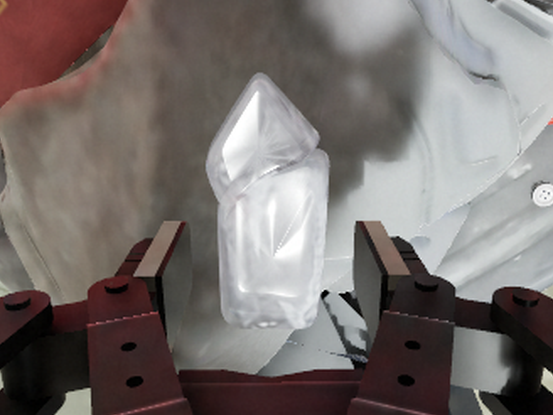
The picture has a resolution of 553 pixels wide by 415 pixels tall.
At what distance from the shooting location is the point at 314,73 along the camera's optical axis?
17.5 cm

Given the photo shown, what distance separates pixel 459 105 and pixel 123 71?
11.4 centimetres

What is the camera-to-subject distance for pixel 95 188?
181mm

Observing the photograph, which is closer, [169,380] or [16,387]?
[169,380]

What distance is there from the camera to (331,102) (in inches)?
7.00

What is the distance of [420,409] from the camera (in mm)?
70

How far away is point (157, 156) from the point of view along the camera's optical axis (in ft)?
0.575

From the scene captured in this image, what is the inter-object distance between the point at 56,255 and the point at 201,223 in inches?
2.24

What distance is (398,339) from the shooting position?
0.085 m

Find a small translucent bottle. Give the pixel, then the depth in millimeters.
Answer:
(267, 285), 176 millimeters

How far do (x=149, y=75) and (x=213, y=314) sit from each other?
8.9cm

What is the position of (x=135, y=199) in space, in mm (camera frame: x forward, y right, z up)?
(177, -47, 3)

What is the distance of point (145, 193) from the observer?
0.176 m

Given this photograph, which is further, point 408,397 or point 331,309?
point 331,309

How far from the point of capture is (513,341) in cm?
10.4

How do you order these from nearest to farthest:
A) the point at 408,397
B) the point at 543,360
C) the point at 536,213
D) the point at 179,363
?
the point at 408,397, the point at 543,360, the point at 179,363, the point at 536,213

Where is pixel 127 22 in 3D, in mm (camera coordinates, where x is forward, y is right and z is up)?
(172, -49, 61)

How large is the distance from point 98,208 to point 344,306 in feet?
0.446
